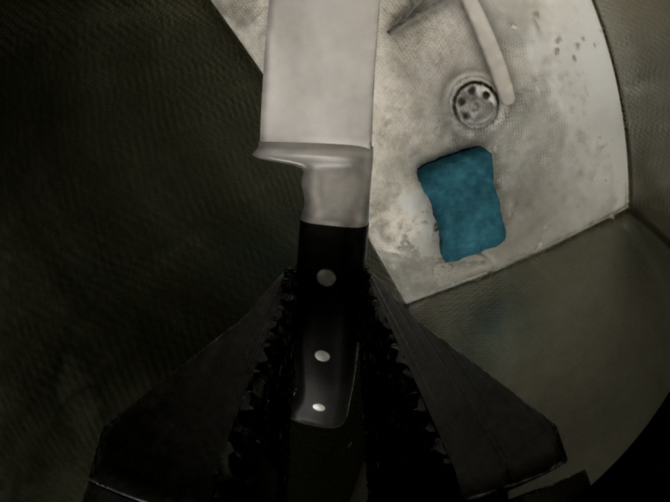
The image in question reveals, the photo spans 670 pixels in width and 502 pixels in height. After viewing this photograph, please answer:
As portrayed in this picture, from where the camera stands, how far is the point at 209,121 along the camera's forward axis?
176 millimetres

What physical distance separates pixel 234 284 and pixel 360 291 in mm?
105

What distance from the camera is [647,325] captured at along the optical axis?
154 mm

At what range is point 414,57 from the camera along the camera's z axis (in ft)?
0.694

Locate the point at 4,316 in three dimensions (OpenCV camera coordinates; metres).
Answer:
(-0.135, 0.027, 0.065)

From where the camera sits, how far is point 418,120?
0.244 meters

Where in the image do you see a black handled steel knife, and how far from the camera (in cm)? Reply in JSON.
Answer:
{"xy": [335, 68], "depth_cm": 7.0}

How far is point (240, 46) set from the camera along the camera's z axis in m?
0.212

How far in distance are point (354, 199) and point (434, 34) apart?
0.221 m

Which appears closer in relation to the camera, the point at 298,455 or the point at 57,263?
the point at 57,263

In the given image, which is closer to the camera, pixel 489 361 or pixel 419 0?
pixel 419 0

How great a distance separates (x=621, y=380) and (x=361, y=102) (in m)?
0.278

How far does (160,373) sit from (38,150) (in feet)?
0.414

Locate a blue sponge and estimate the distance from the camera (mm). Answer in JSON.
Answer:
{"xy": [469, 214], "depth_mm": 264}

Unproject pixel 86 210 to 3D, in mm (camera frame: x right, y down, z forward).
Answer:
(-118, -19, 105)

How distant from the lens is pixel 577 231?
0.280 m

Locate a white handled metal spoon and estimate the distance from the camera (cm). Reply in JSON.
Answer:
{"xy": [507, 93], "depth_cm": 20.6}

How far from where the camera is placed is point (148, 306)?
0.125 m

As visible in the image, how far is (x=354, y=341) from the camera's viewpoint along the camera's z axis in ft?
0.324
